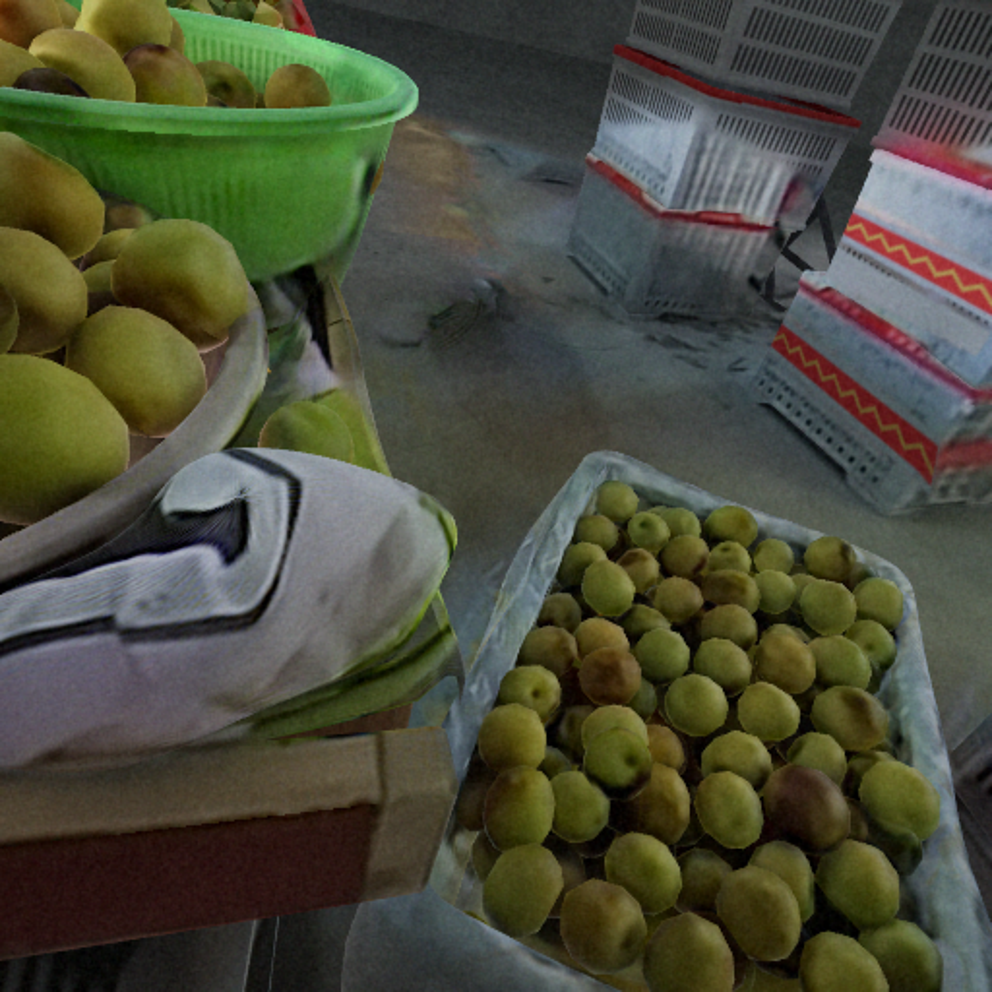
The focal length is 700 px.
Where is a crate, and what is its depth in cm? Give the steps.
Location: (824, 341)
Endpoints: (841, 465), (924, 349)
Size in the image = sqrt((924 - 841)^2 + (465 - 349)^2) = 143 px
True size: about 22.4 cm
Depth = focal length * true size / size in the image = 700 * 22.4 / 143 = 109.7 cm
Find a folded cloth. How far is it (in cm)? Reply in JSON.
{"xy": [262, 628], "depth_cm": 12.5}
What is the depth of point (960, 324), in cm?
98.9
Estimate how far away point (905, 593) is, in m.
0.557
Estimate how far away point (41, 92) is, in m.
0.254
